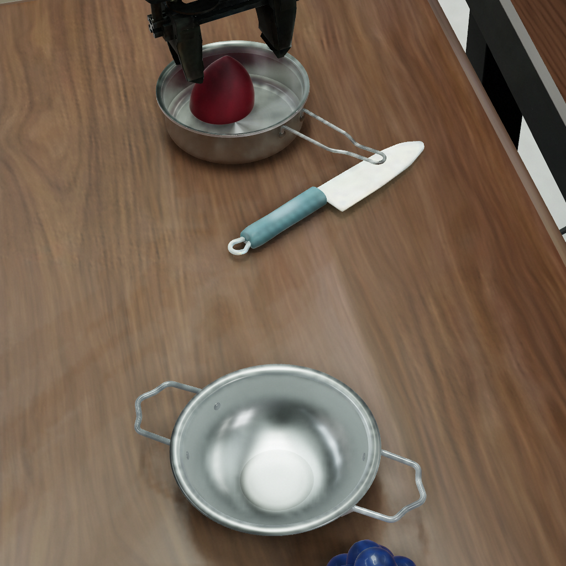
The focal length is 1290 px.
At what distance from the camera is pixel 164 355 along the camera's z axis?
687mm

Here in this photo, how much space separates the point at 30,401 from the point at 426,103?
0.33 m

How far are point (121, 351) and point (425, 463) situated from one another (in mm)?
174

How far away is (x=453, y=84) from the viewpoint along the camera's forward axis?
84.2cm

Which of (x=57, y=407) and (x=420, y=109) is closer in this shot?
(x=57, y=407)

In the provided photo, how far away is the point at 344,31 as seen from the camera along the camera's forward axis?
0.89 m

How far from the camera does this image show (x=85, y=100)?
840 mm

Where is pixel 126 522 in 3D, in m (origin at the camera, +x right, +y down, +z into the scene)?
(-0.075, 0.114, 0.614)

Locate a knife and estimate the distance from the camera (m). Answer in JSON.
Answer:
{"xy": [398, 156], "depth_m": 0.790}

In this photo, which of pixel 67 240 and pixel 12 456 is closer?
pixel 12 456

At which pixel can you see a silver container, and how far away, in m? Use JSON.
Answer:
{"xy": [292, 441], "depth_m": 0.642}

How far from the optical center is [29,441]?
649 millimetres

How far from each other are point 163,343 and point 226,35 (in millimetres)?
283

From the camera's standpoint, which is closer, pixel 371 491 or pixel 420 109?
pixel 371 491

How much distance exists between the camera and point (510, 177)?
0.78 metres

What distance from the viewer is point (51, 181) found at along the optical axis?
786mm

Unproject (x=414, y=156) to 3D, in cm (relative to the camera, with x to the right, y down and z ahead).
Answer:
(8.1, -7.8, 79.0)

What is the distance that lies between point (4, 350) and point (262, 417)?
150 millimetres

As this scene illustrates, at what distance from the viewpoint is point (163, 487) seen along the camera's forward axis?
2.059ft
